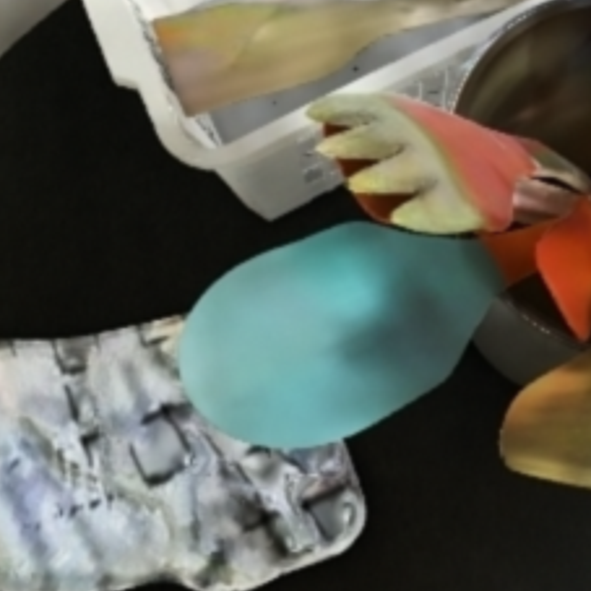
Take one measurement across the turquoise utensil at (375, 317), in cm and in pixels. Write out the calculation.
True size ≈ 5.2 cm
Endpoints: (341, 224), (408, 403)
Size in pixels = √((408 - 341)² + (403 - 224)²) = 191 px
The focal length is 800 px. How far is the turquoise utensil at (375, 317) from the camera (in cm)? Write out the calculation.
Depth = focal length × true size / size in pixels = 800 × 5.2 / 191 = 21.8 cm
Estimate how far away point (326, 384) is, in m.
0.198
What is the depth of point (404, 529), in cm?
37.9
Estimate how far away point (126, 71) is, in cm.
35.2
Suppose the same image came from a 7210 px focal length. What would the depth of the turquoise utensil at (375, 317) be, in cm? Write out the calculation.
Depth = focal length × true size / size in pixels = 7210 × 5.2 / 191 = 196.3 cm
